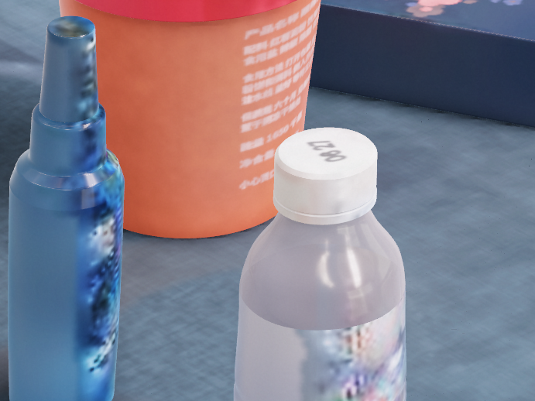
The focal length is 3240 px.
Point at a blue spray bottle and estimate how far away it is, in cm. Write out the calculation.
Position in the image: (66, 289)
Opposite edges: (8, 262), (121, 264)
Size in pixels = √((121 - 8)² + (264 - 262)²) = 113 px
Real size ≈ 4.0 cm
Distance = focal length · real size / size in pixels = 3240 · 4.0 / 113 = 114.7 cm
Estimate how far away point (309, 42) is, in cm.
128.8
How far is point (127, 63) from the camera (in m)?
1.258
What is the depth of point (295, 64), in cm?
128.2
